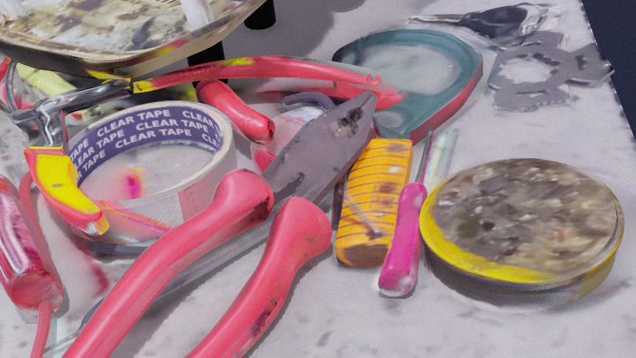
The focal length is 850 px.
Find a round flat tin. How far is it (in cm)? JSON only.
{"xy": [483, 210], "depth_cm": 40.7}
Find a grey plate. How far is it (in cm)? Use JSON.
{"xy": [591, 62], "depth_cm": 55.0}
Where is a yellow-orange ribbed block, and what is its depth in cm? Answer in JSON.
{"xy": [370, 205], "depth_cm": 43.4}
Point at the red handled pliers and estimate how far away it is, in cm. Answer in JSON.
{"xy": [347, 127], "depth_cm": 45.8}
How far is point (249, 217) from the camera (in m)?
0.405
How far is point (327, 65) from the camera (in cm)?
50.5
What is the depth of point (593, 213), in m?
0.401
